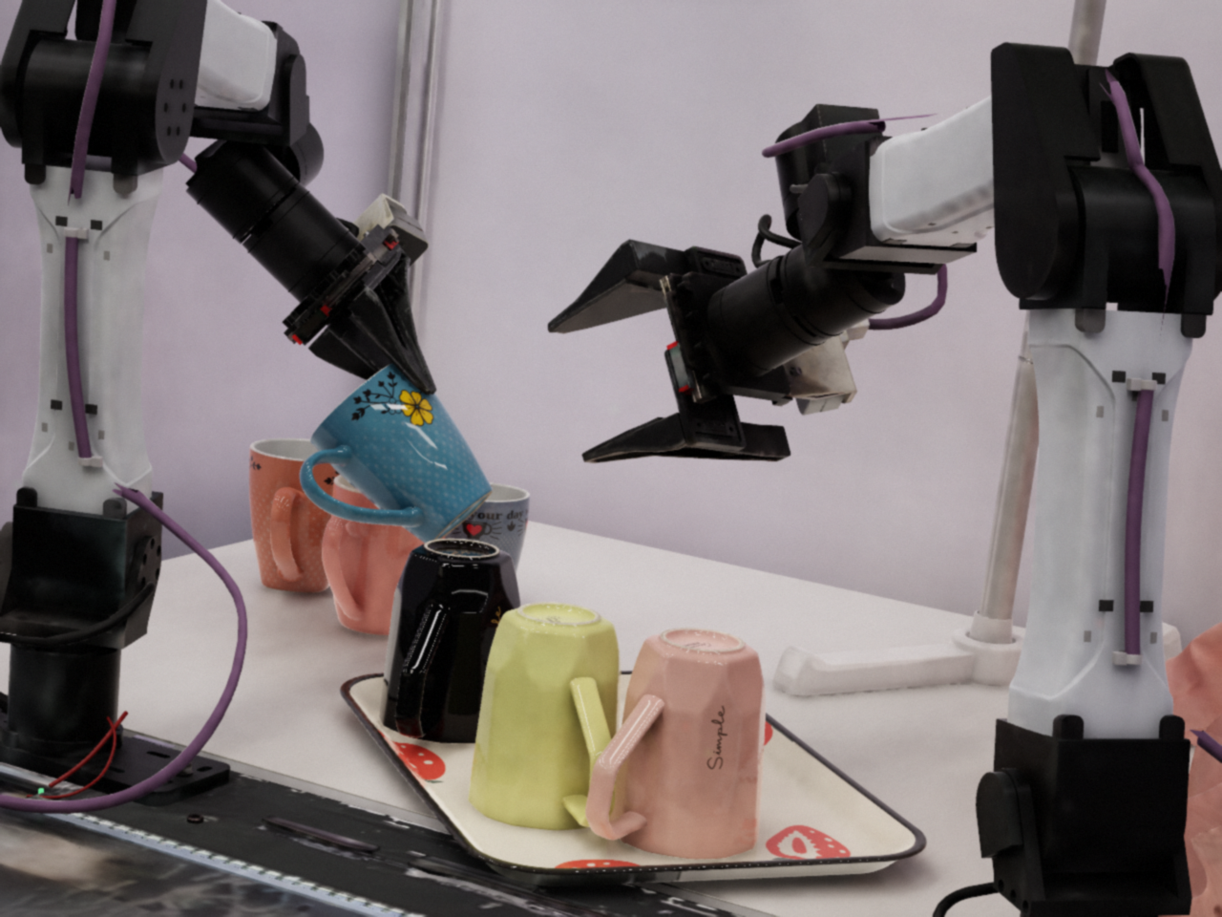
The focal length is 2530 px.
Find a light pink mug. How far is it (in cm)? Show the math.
Position in the image: (669, 730)
Endpoints: (669, 856), (687, 627)
Span in pixels = sqrt((687 - 669)^2 + (856 - 627)^2) = 230 px
True span ≈ 12.8 cm
Distance = focal length * true span / span in pixels = 2530 * 12.8 / 230 = 140.8 cm
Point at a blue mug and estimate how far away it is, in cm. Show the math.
Position in the image: (390, 457)
Endpoints: (335, 408), (454, 528)
Span in pixels = sqrt((454 - 335)^2 + (528 - 408)^2) = 169 px
True span ≈ 11.7 cm
Distance = focal length * true span / span in pixels = 2530 * 11.7 / 169 = 175.2 cm
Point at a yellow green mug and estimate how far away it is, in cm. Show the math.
Position in the image: (558, 688)
Endpoints: (533, 828), (566, 603)
Span in pixels = sqrt((566 - 533)^2 + (828 - 603)^2) = 227 px
True span ≈ 12.9 cm
Distance = focal length * true span / span in pixels = 2530 * 12.9 / 227 = 143.8 cm
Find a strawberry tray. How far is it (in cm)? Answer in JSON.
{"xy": [809, 787], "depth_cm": 151.1}
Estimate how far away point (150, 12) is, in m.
1.38
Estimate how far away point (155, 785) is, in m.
1.31
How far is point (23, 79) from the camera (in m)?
1.38
